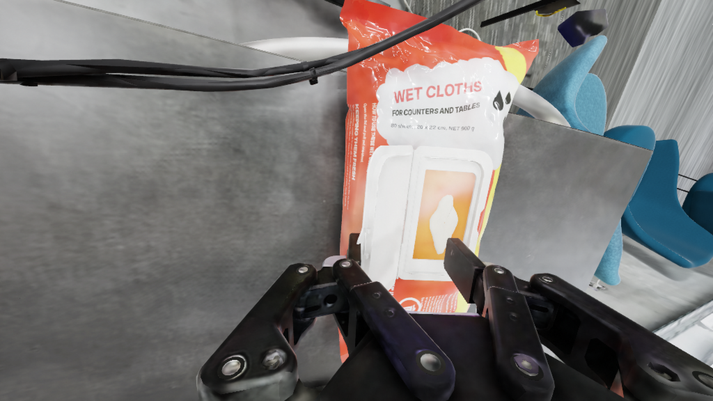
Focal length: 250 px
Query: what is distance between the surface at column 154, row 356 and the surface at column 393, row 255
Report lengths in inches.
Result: about 8.1 inches
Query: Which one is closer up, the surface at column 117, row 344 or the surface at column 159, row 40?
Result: the surface at column 159, row 40
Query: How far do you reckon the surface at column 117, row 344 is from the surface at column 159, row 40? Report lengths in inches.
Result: about 8.3 inches
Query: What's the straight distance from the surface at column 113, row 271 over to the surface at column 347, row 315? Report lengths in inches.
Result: about 6.6 inches
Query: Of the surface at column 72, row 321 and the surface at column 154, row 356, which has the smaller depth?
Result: the surface at column 72, row 321
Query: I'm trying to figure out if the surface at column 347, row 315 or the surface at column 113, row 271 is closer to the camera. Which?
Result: the surface at column 347, row 315
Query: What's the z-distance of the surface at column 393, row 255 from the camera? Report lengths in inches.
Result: about 7.5 inches
